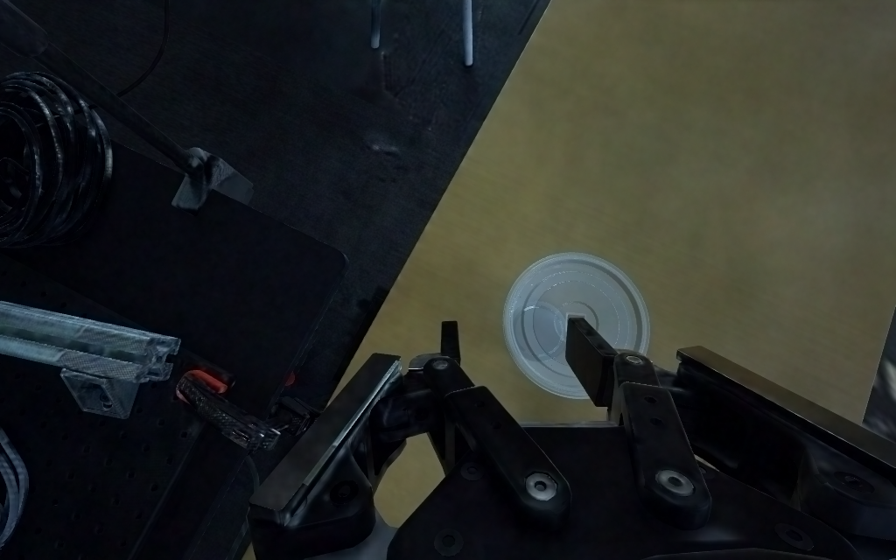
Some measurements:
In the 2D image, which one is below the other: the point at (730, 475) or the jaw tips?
The point at (730, 475).
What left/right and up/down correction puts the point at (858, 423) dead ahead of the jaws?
Right 14.1 inches and down 6.0 inches.
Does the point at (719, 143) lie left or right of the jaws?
Right.
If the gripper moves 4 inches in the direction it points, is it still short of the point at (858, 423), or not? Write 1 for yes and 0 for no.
1
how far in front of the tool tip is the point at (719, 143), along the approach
10.4 inches.
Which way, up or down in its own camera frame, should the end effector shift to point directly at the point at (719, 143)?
Up.
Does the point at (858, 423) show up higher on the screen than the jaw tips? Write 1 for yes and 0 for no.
0.
